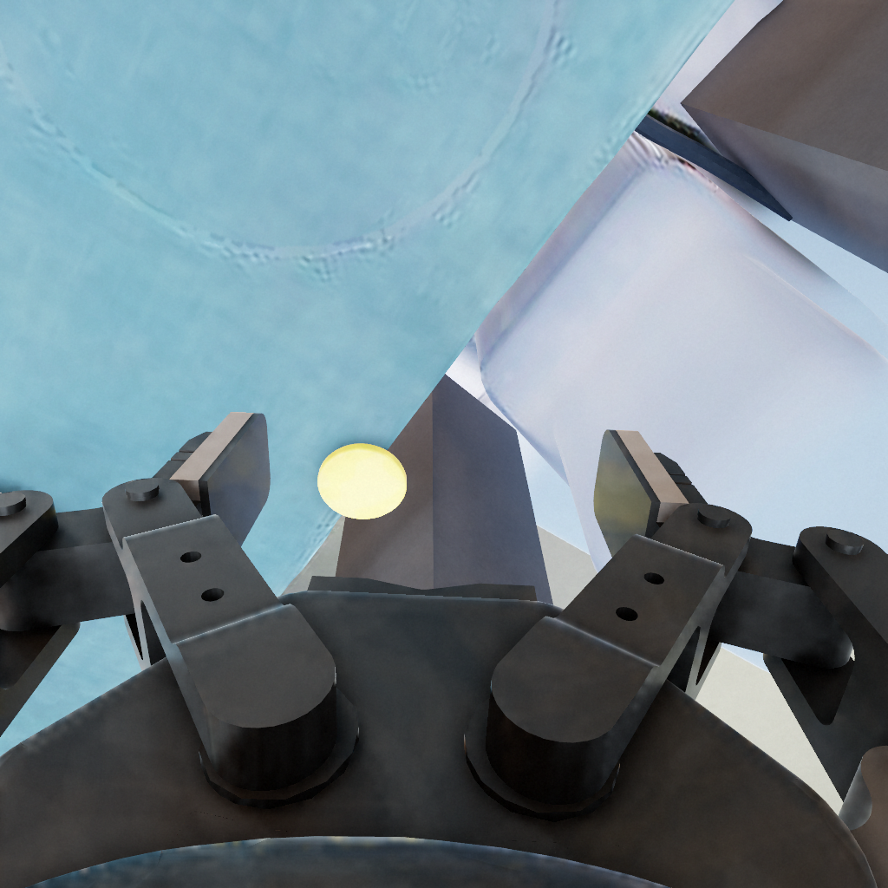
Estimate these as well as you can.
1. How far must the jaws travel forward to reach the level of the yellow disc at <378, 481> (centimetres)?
17.7 cm.
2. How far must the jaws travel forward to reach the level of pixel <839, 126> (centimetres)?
30.1 cm.
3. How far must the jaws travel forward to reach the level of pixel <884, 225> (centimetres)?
29.3 cm.
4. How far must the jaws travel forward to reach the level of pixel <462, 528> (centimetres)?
32.9 cm.
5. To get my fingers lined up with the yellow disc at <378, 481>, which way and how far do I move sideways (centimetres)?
3.6 cm to the left.
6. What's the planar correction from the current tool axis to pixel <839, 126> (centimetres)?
23.9 cm to the right; 8.5 cm up.
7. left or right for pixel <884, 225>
Right.
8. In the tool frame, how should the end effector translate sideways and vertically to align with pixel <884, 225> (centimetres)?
27.6 cm to the right; 2.8 cm up.
